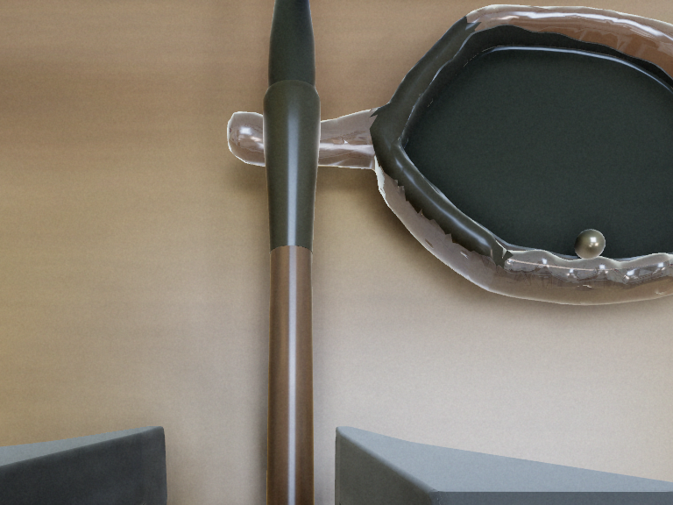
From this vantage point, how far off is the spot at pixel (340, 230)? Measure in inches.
7in
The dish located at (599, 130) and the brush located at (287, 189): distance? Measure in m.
0.07m
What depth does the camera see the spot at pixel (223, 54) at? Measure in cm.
19cm
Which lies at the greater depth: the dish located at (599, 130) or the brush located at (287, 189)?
The dish
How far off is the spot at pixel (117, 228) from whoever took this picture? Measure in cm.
17cm
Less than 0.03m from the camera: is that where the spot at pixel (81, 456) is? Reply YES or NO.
NO
